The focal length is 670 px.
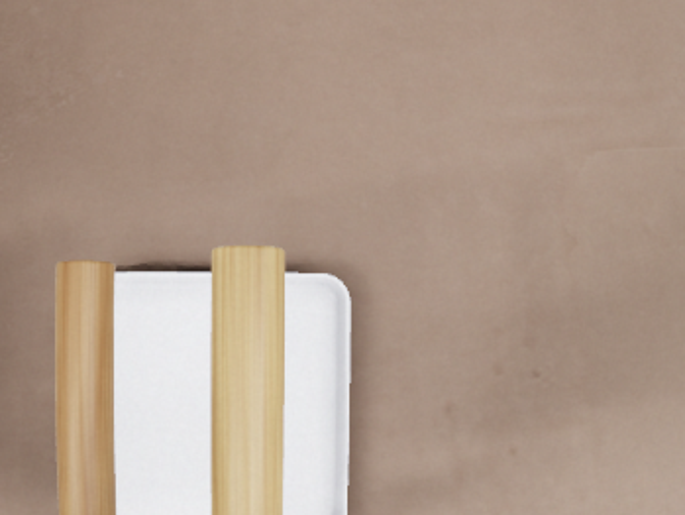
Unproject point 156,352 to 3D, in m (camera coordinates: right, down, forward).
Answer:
(-0.072, 0.036, 0.250)

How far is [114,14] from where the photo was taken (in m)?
0.28

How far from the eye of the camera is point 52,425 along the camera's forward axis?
0.25 metres

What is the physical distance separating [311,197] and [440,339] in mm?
80

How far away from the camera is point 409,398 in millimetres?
273

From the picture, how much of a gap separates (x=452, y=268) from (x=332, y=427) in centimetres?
8.3

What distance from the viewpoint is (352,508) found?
26.4cm

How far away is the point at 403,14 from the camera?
0.29 meters

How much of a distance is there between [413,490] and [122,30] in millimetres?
236

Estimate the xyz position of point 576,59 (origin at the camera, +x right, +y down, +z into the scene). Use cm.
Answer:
(11.3, -9.5, 30.2)

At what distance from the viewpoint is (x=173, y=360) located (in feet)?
0.82

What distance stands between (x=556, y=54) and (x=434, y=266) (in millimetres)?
121

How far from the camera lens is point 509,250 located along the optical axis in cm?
28.6

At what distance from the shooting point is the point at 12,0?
10.74 inches

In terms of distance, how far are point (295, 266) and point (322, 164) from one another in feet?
0.15

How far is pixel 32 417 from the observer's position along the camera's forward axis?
25.2 cm

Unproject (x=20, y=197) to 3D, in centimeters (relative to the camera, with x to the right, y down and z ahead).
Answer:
(-13.6, -2.8, 26.3)
